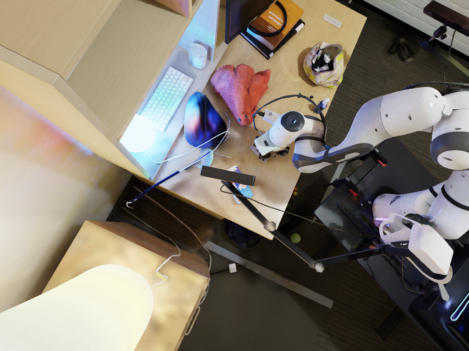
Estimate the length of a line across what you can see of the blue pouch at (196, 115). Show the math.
Real span ≈ 19.2 cm
Opposite edges: (188, 100), (210, 139)
Span in the image = √((210 − 188)² + (139 − 100)²) = 45 px
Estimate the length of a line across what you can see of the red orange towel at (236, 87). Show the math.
Real span ≈ 22.5 cm
Opposite edges: (212, 76), (260, 99)
Span in the image = √((260 − 212)² + (99 − 76)²) = 53 px
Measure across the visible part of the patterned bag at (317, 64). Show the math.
Real span ≈ 17.5 cm
Opposite edges: (303, 63), (343, 66)
Span in the image = √((343 − 303)² + (66 − 63)²) = 40 px
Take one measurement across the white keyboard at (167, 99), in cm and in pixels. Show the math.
Real span ≈ 11.4 cm
Opposite edges: (153, 92), (178, 106)
Span in the image = √((178 − 153)² + (106 − 92)²) = 29 px
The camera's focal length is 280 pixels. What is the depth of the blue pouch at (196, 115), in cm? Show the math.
Depth = focal length × real span ÷ span in the image = 280 × 19.2 ÷ 45 = 119.5 cm
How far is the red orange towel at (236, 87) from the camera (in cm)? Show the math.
Depth = focal length × real span ÷ span in the image = 280 × 22.5 ÷ 53 = 118.9 cm
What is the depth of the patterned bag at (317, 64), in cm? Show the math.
Depth = focal length × real span ÷ span in the image = 280 × 17.5 ÷ 40 = 122.5 cm
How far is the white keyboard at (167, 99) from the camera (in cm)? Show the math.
Depth = focal length × real span ÷ span in the image = 280 × 11.4 ÷ 29 = 110.1 cm
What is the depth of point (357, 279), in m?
1.913
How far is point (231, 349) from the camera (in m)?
1.727
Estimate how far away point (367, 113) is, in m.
0.709
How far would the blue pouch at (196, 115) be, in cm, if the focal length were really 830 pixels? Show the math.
Depth = focal length × real span ÷ span in the image = 830 × 19.2 ÷ 45 = 354.1 cm
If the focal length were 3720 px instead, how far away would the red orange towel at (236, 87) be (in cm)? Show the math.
Depth = focal length × real span ÷ span in the image = 3720 × 22.5 ÷ 53 = 1579.2 cm
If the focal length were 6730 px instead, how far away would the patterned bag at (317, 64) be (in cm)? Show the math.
Depth = focal length × real span ÷ span in the image = 6730 × 17.5 ÷ 40 = 2944.4 cm
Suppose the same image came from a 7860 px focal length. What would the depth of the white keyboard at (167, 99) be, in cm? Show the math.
Depth = focal length × real span ÷ span in the image = 7860 × 11.4 ÷ 29 = 3089.8 cm
